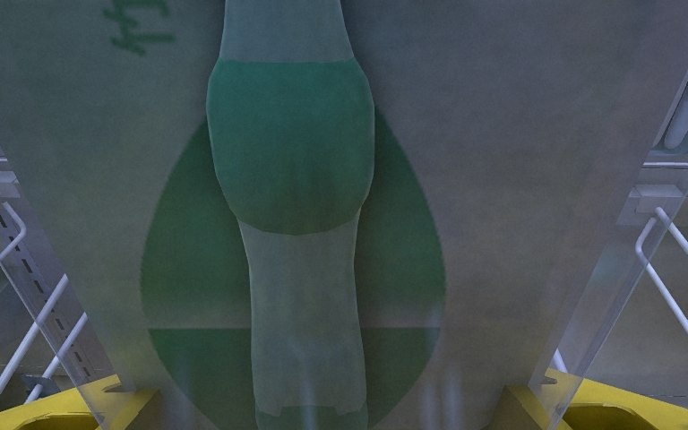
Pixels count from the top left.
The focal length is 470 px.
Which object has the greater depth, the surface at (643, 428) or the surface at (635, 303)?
surface at (635, 303)

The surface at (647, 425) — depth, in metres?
0.064

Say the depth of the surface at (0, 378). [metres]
0.257

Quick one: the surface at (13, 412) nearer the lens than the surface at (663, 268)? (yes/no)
Yes

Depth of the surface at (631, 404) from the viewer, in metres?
0.069

